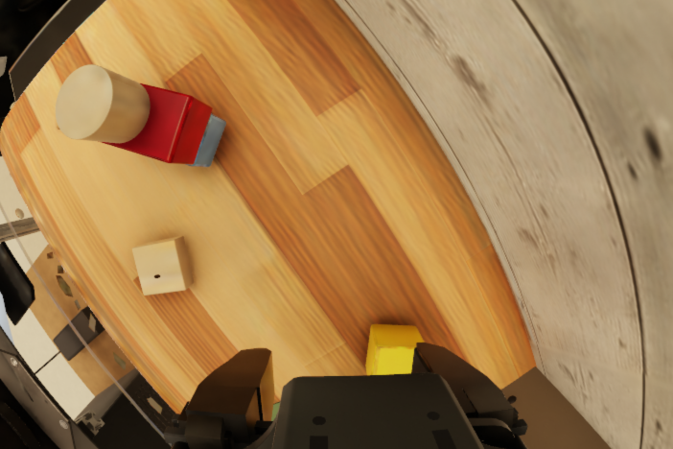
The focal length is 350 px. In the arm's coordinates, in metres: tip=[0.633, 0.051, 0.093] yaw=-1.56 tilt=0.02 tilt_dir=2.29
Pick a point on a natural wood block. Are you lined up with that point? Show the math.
Natural wood block: at (167, 273)
Where the gripper would land: (337, 297)
Offset right in the picture ~ -0.097 m
Offset up in the picture ~ 0.018 m
Picture right, in the arm's axes = (cos(yaw), sin(yaw)) = (cos(-1.56), sin(-1.56)) = (0.011, -1.000)
Picture up, in the arm's axes = (-sin(yaw), cos(yaw)) = (1.000, 0.011)
Move = offset right * picture right + offset up * picture up = -0.097 * (0.011, -1.000) + 0.018 * (1.000, 0.011) = (0.017, 0.097) m
Target = tip + move = (0.633, 0.051) + (0.017, 0.097) = (0.650, 0.148) m
Length of the move = sqrt(0.017**2 + 0.097**2) = 0.098 m
Lined up (within 0.02 m)? 0.098 >= 0.02, so no
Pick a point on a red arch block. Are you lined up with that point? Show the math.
Red arch block: at (167, 135)
Where the gripper would land: (337, 297)
Offset right in the picture ~ -0.070 m
Offset up in the picture ~ 0.089 m
Picture right, in the arm's axes = (cos(yaw), sin(yaw)) = (cos(-1.56), sin(-1.56)) = (0.011, -1.000)
Picture up, in the arm's axes = (-sin(yaw), cos(yaw)) = (1.000, 0.011)
Move = offset right * picture right + offset up * picture up = -0.070 * (0.011, -1.000) + 0.089 * (1.000, 0.011) = (0.088, 0.071) m
Target = tip + move = (0.633, 0.051) + (0.088, 0.071) = (0.721, 0.122) m
Length of the move = sqrt(0.088**2 + 0.071**2) = 0.113 m
Lined up (within 0.02 m)? 0.113 >= 0.02, so no
